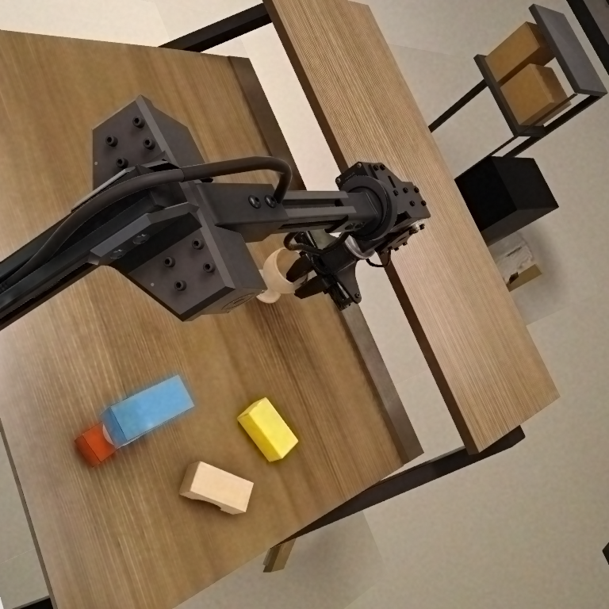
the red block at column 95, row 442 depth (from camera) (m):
0.47
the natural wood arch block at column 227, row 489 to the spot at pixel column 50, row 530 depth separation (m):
0.07
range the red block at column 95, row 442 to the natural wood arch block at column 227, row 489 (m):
0.13
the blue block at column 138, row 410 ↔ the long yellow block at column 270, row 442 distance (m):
0.19
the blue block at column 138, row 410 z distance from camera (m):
0.41
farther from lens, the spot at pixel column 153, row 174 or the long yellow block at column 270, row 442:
long yellow block at column 270, row 442
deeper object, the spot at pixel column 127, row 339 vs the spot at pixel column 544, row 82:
spot at pixel column 544, row 82
